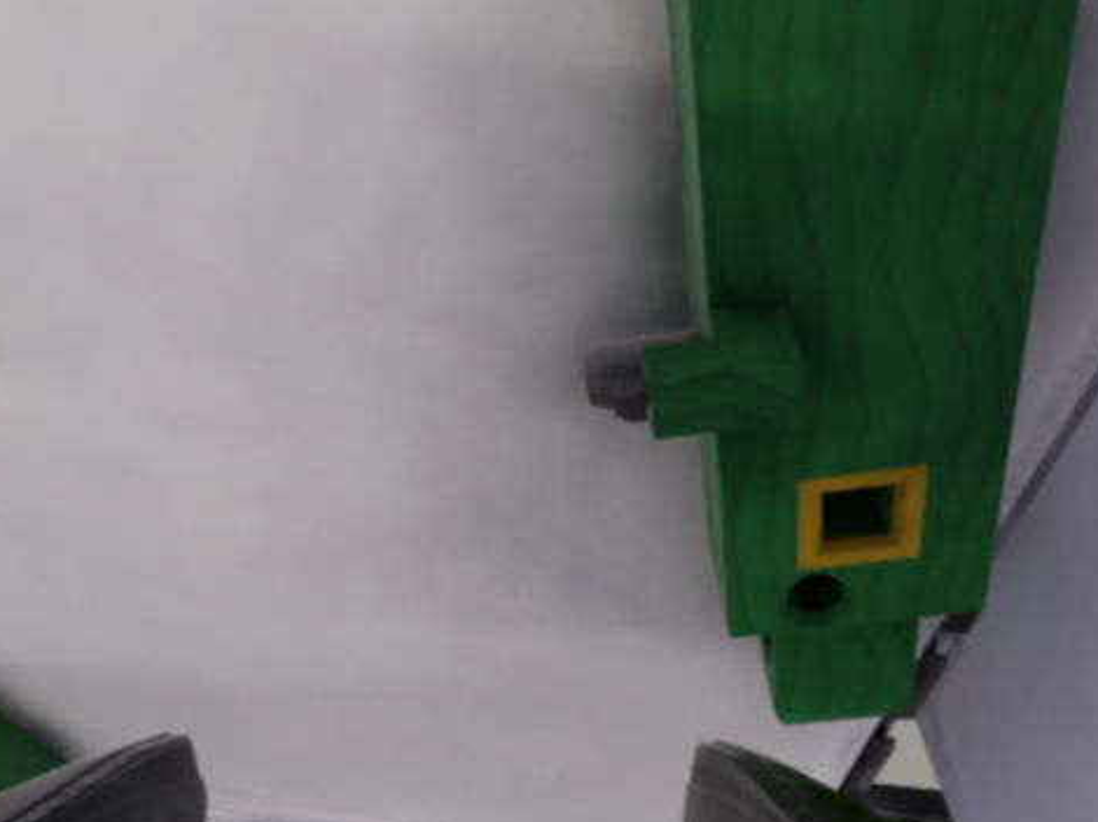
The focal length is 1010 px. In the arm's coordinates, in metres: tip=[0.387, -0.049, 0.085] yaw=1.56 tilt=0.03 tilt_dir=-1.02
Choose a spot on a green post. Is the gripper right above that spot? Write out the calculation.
Green post: at (900, 206)
Going straight down, the gripper lands at: (469, 408)
Gap right in the image ≈ 0.052 m
Gap up in the image ≈ 0.048 m
Image right, in the arm's axes = (cos(yaw), sin(yaw)) = (cos(1.56), sin(1.56)) = (0.011, 1.000)
Image up, in the arm's axes = (-sin(yaw), cos(yaw)) = (-1.000, 0.011)
Move = gap right * image right + gap up * image up = 0.052 * (0.011, 1.000) + 0.048 * (-1.000, 0.011) = (-0.047, 0.053) m
Target = tip + move = (0.387, -0.049) + (-0.047, 0.053) = (0.340, 0.004) m
Distance to move = sqrt((-0.047)^2 + 0.053^2) = 0.071 m
Lined up (within 0.02 m)? 0.071 >= 0.02, so no
